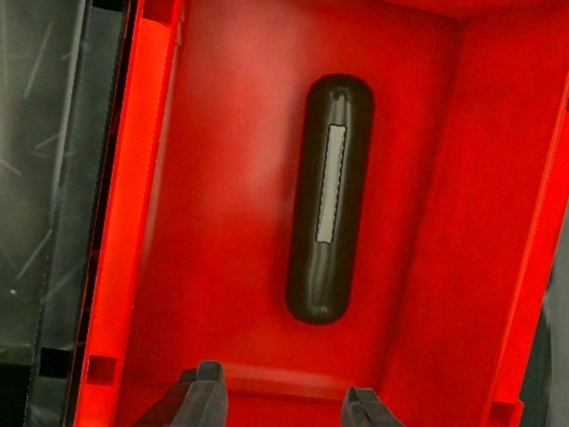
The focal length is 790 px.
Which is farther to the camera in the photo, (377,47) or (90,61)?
(377,47)

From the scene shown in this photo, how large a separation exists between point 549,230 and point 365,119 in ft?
0.226

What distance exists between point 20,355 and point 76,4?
11.8cm

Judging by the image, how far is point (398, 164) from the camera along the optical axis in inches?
11.18

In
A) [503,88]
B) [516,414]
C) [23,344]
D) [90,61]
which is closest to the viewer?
[90,61]

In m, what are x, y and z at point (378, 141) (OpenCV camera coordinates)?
(0.033, -0.025, 0.281)

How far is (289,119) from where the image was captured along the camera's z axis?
273 millimetres

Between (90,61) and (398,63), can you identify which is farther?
(398,63)

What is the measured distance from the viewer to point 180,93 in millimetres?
266

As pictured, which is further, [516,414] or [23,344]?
[23,344]

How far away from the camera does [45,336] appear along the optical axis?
19.2 centimetres

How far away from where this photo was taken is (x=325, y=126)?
251 mm

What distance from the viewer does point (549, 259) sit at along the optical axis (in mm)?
215

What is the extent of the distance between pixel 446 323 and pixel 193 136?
104mm

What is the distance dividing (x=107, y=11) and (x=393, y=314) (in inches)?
6.29

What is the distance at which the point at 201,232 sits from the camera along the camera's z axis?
27.4 centimetres

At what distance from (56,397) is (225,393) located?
73 millimetres

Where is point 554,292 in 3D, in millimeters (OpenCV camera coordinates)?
(106, 31, 309)

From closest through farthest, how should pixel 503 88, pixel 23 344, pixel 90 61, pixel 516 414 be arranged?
pixel 90 61
pixel 516 414
pixel 503 88
pixel 23 344

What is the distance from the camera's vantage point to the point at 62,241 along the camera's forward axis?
7.47 inches

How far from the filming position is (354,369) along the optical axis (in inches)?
11.57

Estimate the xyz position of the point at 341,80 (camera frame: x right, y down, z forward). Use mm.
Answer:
(18, -42, 252)

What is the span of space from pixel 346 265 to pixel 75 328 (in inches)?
3.82
